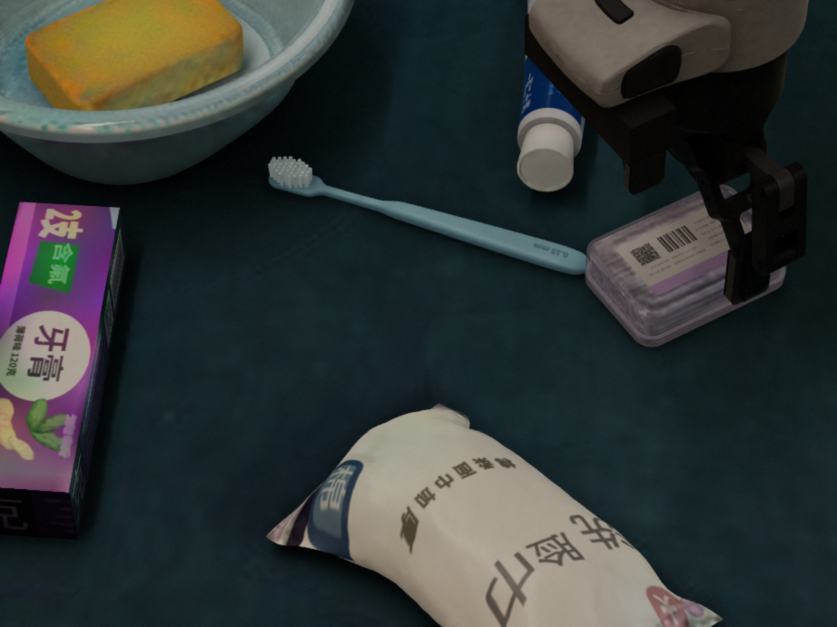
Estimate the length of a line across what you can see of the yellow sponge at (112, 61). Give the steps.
Actual size ≈ 11.6 cm
Opposite edges: (41, 92), (229, 11)
Apparent size = sqrt((229 - 41)^2 + (92 - 11)^2) = 205 px
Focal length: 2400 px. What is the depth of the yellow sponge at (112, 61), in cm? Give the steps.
Distance = focal length * actual size / apparent size = 2400 * 11.6 / 205 = 135.8 cm
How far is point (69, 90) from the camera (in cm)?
133.4
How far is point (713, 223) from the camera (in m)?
1.275
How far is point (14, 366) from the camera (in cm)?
119.5
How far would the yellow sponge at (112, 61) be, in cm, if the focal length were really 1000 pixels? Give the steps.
Distance = focal length * actual size / apparent size = 1000 * 11.6 / 205 = 56.6 cm
